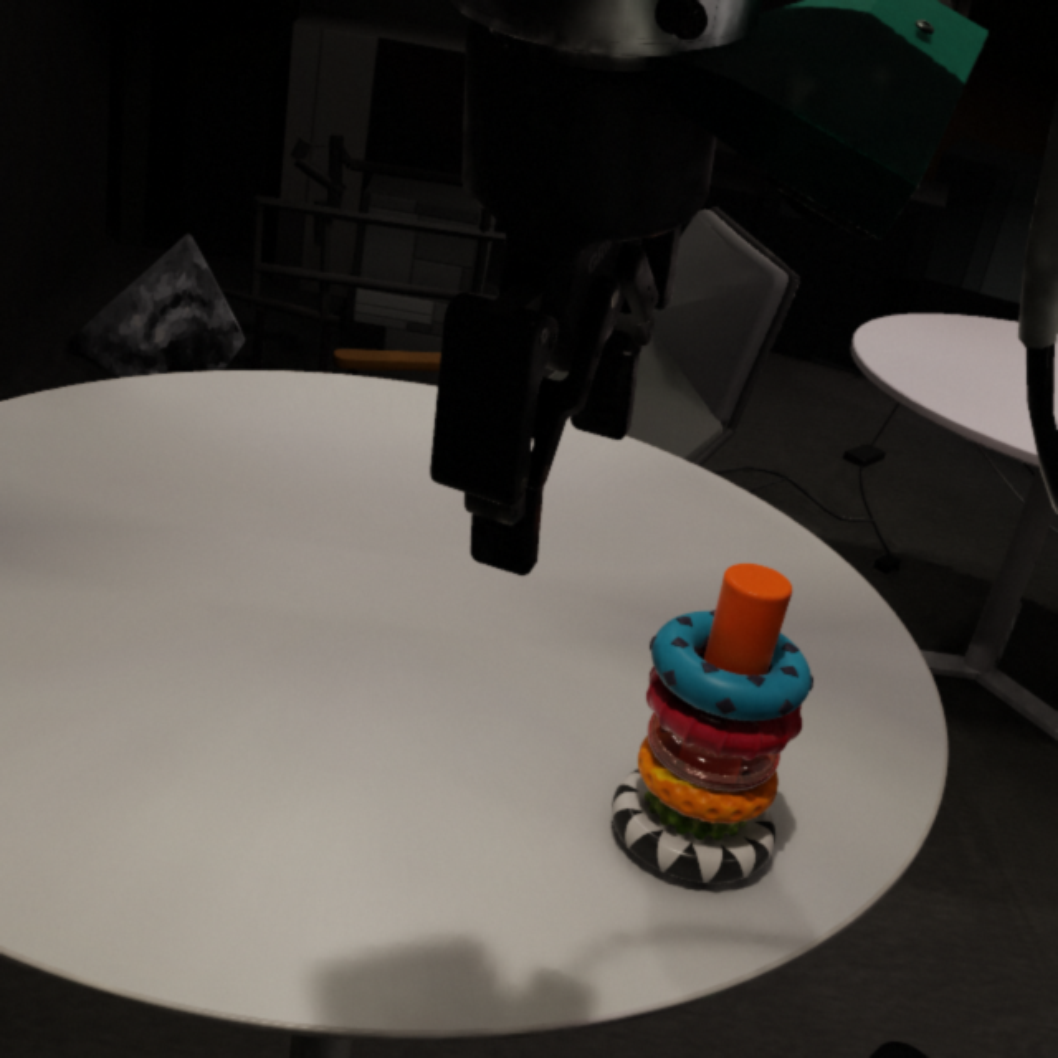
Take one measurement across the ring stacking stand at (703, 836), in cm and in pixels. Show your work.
Actual size ≈ 10.2 cm
Edge pixels: (611, 809), (770, 857)
Apparent size = √((770 − 611)² + (857 − 809)²) = 166 px
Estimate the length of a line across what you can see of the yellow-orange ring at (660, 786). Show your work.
Actual size ≈ 8.3 cm
Edge pixels: (638, 768), (771, 804)
Apparent size = √((771 − 638)² + (804 − 768)²) = 138 px
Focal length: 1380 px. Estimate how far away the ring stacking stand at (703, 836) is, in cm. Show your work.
Distance from the camera = focal length × actual size / apparent size = 1380 × 10.2 / 166 = 84.8 cm
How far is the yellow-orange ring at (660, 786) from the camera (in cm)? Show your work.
Distance from the camera = focal length × actual size / apparent size = 1380 × 8.3 / 138 = 83.0 cm
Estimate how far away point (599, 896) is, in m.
0.82
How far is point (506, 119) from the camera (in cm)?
37.8
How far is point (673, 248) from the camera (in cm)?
49.2
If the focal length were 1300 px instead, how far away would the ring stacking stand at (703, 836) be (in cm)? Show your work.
Distance from the camera = focal length × actual size / apparent size = 1300 × 10.2 / 166 = 79.9 cm
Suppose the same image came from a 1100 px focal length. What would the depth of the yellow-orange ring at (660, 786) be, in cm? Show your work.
Distance from the camera = focal length × actual size / apparent size = 1100 × 8.3 / 138 = 66.2 cm
